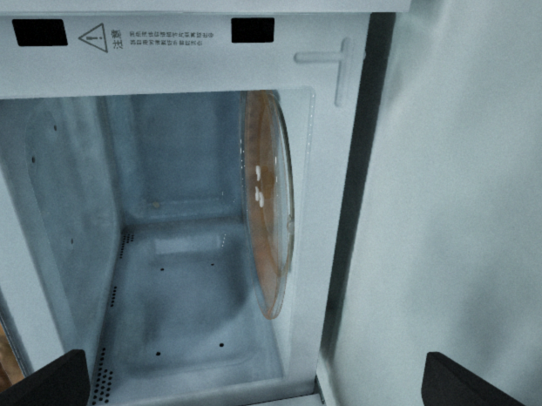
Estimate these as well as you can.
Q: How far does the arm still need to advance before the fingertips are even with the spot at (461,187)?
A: around 9 centimetres
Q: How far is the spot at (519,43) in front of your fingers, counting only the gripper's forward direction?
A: around 7 centimetres
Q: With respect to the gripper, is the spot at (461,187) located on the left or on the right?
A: right
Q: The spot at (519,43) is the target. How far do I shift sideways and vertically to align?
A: 10 centimetres right and 8 centimetres up
